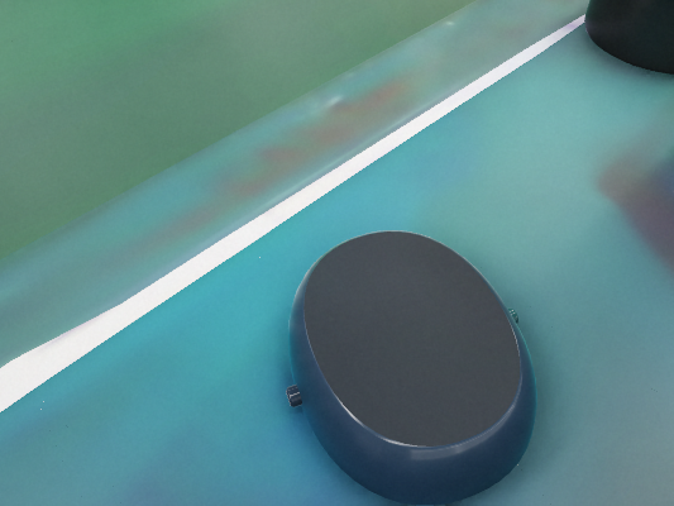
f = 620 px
**Tell me how far into the scene the spot at pixel 541,291 sits, measured from the camera.
1. 10.7 cm
2. 15.5 cm
3. 22.5 cm**
3. 22.5 cm

**How far is the spot at pixel 109,454 from me, looking through this camera?
1. 8.2 cm
2. 5.3 cm
3. 12.7 cm
4. 19.6 cm**
4. 19.6 cm

**What is the direct line distance between the spot at pixel 109,454 and the spot at pixel 582,156?
1. 7.9 cm
2. 22.5 cm
3. 11.2 cm
4. 15.9 cm**
2. 22.5 cm

**How far is the spot at pixel 396,62 away from the spot at pixel 215,34?
1. 11.7 cm
2. 5.8 cm
3. 2.9 cm**
1. 11.7 cm

**Find the distance between the spot at pixel 589,246 and the spot at pixel 541,291.
1. 5.1 cm
2. 2.0 cm
3. 3.2 cm**
3. 3.2 cm

**Say which is nearer to the lens: the spot at pixel 589,246 or the spot at pixel 278,66.
1. the spot at pixel 278,66
2. the spot at pixel 589,246**
2. the spot at pixel 589,246

**i need the depth for the spot at pixel 582,156
1. 51.6 cm
2. 27.4 cm**
2. 27.4 cm

